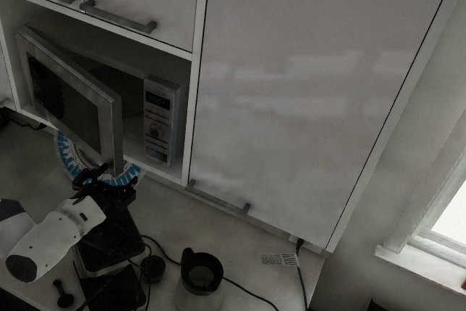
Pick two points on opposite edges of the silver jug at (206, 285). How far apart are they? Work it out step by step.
Physical size ≈ 13.9 cm
Opposite edges: (178, 280), (222, 288)
Size in pixels = √((222 − 178)² + (288 − 280)²) = 45 px
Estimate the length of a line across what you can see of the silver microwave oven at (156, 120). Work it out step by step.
Physical size ≈ 9.0 cm
Opposite edges: (143, 120), (177, 122)
Size in pixels = √((177 − 143)² + (122 − 120)²) = 34 px
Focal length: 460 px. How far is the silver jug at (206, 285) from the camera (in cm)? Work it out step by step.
Depth = focal length × physical size ÷ size in pixels = 460 × 13.9 ÷ 45 = 142.1 cm
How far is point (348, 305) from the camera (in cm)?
185.4
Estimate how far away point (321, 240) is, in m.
1.126
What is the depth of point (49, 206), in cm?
173.6
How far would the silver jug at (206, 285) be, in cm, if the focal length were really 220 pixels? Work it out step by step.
Depth = focal length × physical size ÷ size in pixels = 220 × 13.9 ÷ 45 = 68.0 cm
